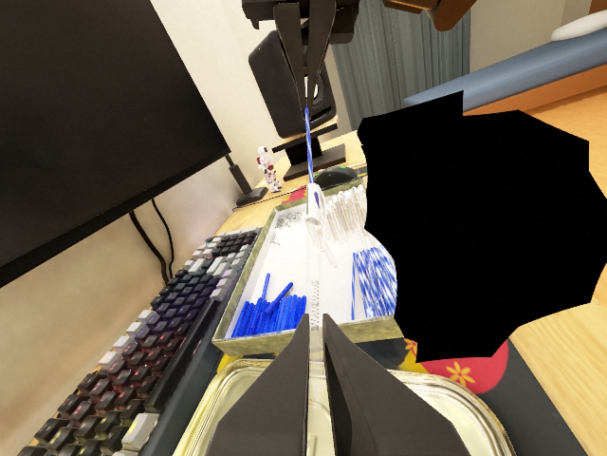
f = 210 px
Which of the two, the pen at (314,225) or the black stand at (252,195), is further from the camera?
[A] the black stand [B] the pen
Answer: A
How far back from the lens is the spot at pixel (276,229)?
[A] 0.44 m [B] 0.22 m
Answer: A
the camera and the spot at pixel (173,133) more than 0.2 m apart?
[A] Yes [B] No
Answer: A
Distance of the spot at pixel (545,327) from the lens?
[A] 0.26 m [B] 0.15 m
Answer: B
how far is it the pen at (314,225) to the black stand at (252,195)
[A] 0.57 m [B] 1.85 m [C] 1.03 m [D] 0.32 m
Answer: A
